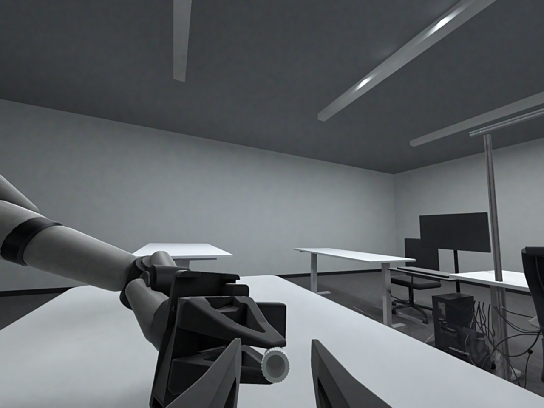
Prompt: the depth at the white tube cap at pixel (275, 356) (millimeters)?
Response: 137

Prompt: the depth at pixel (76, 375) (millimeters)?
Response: 323

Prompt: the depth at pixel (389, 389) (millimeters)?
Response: 315

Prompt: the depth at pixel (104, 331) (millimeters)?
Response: 460

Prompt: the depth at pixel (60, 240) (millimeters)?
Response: 286

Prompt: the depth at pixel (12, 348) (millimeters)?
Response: 389

